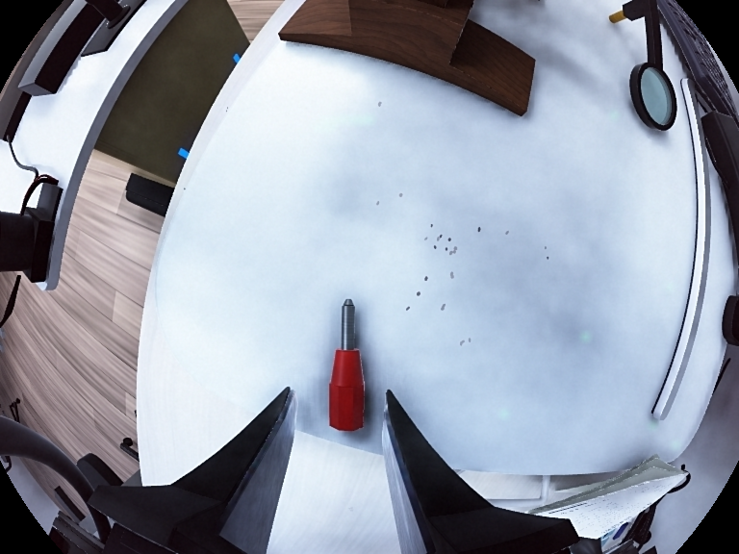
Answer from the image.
the white paper @ <588, 508> z-depth (centimetres): 10.4
the lock pin @ <351, 386> camera range (centimetres): 9.7
the magnifier @ <643, 108> observed depth (centimetres): 9.5
the lock pin @ <351, 386> / the white paper @ <588, 508> distance (centimetres): 19.3
